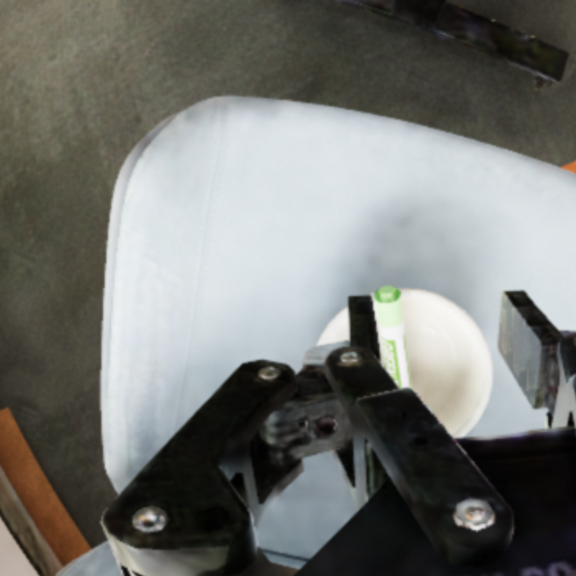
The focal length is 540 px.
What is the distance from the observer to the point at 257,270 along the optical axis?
0.434m

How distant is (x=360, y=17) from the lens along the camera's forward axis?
0.960 metres

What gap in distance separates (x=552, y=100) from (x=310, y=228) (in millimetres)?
780

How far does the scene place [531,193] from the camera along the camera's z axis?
40.4 centimetres

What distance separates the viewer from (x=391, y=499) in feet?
0.273

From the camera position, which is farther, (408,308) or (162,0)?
(162,0)

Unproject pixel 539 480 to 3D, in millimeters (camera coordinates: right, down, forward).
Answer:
(41, 34, 81)

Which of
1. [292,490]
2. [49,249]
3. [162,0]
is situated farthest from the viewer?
[49,249]

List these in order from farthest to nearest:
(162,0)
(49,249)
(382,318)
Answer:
(49,249), (162,0), (382,318)

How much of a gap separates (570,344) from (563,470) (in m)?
0.045

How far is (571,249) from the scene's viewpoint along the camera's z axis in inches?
15.70

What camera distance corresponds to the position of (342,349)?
0.413 feet

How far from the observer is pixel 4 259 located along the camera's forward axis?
3.730 ft

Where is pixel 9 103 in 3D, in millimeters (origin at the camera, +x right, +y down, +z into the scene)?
(-653, -389, 1084)

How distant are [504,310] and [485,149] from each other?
297 mm

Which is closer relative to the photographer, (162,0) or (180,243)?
(180,243)

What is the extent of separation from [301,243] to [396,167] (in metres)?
0.097

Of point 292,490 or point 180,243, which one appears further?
point 292,490

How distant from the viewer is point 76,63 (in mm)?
1049

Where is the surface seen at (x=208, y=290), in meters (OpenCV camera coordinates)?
(-0.064, 0.003, 0.435)

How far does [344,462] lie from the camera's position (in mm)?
122

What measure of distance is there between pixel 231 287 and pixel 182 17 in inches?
31.82

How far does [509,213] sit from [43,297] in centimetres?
103.1
